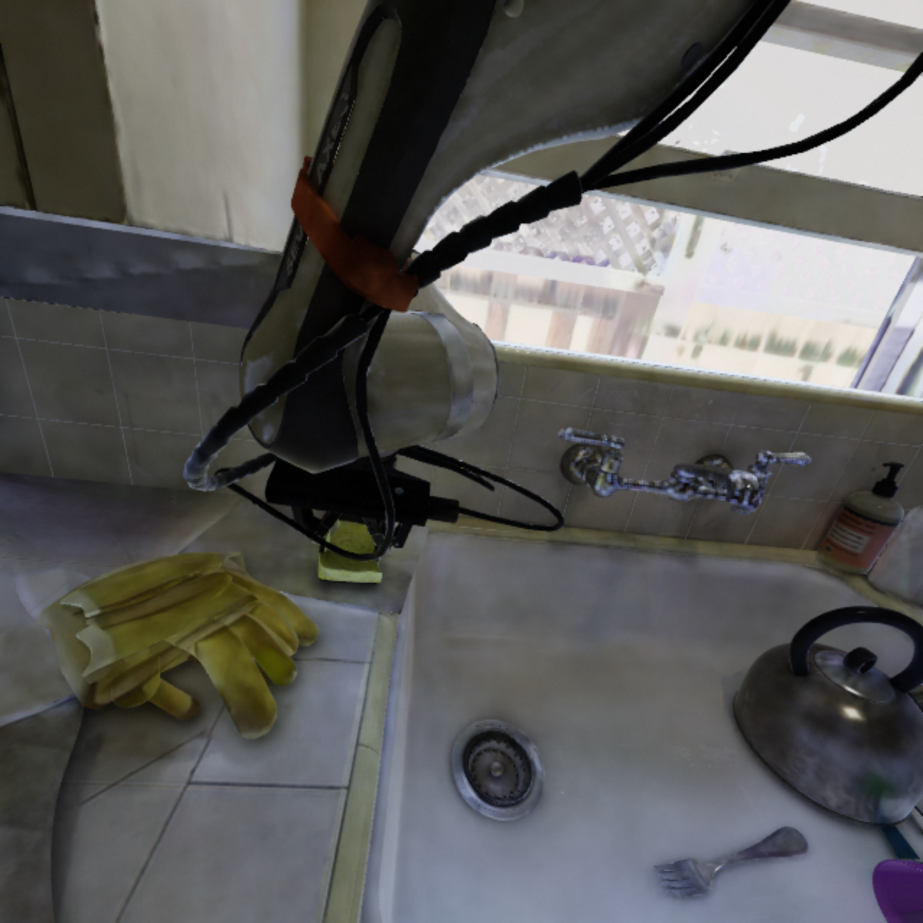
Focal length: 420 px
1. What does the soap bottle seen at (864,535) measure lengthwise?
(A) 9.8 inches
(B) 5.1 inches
B
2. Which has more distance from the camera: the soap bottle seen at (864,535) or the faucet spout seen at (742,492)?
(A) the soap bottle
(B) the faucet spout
A
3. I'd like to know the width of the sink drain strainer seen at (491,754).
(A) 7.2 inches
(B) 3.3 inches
B
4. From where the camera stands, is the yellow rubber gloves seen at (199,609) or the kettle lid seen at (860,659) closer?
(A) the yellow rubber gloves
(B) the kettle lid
A
